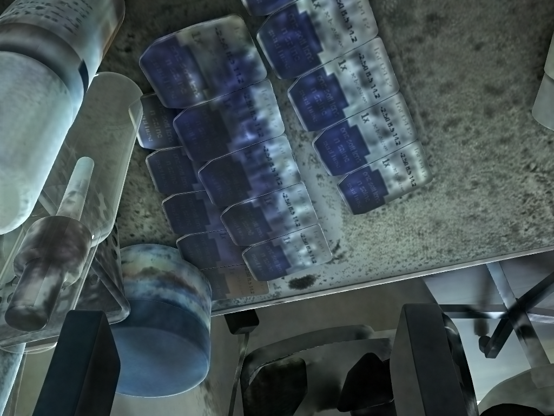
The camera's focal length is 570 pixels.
Question: What is the distance between the blue white pack at (333,65) and the surface at (219,381), measured point to point?
Answer: about 80 cm

Question: 16 cm — is the surface at (492,234) closer than that to the camera?
Answer: no

Question: Under 21 cm from the camera, the surface at (538,166)?
Answer: no

Question: In this image, is the surface at (209,259) over 14 cm away from the camera?
Answer: yes

